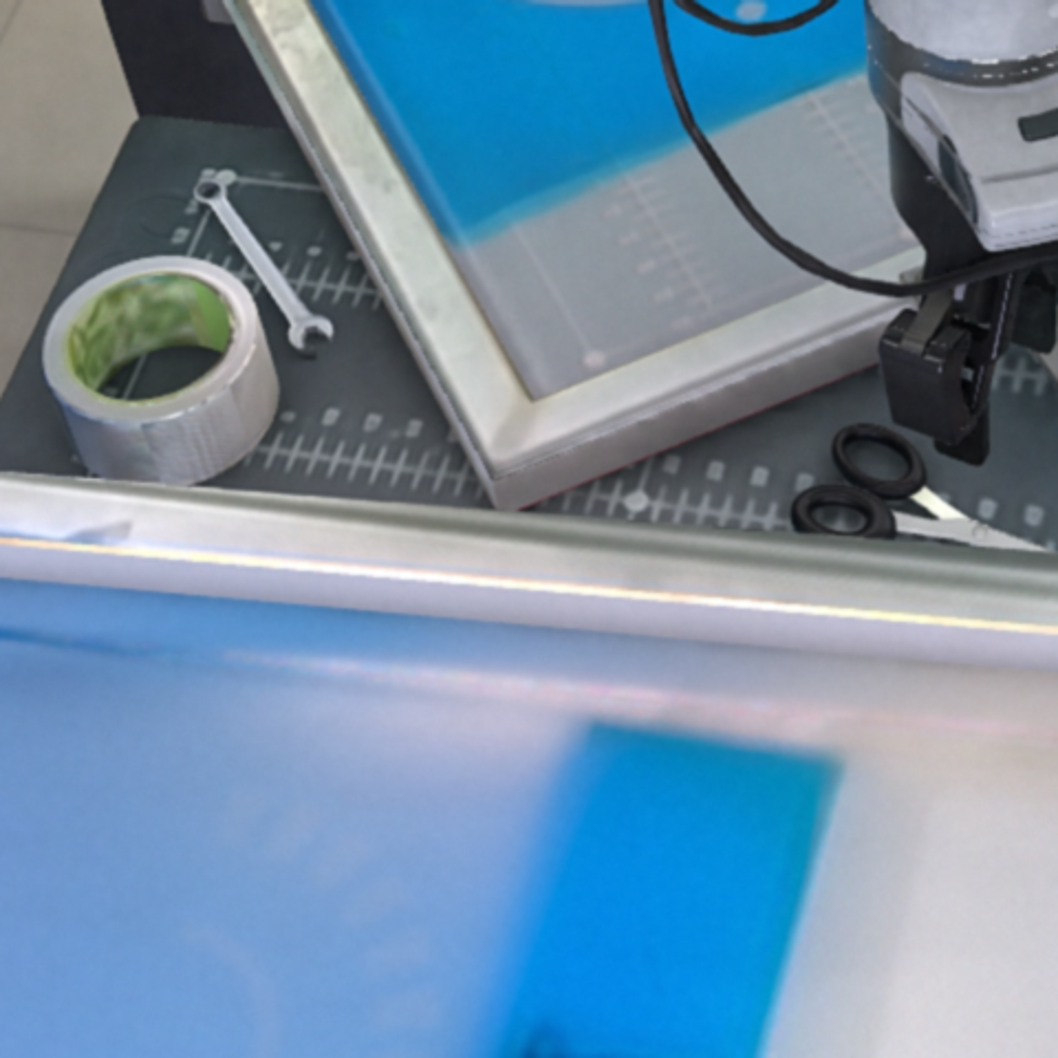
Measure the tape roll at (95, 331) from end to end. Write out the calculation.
True size ≈ 10.9 cm
Edge pixels: (124, 264), (196, 482)
Size in pixels = √((196 - 124)² + (482 - 264)²) = 230 px
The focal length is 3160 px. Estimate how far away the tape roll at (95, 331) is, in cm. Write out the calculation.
Distance = focal length · true size / size in pixels = 3160 · 10.9 / 230 = 149.8 cm
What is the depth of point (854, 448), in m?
1.389
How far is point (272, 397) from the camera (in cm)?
143.8
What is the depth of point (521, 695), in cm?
118.5
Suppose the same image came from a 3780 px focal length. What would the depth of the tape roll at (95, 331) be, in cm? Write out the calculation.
Distance = focal length · true size / size in pixels = 3780 · 10.9 / 230 = 179.1 cm
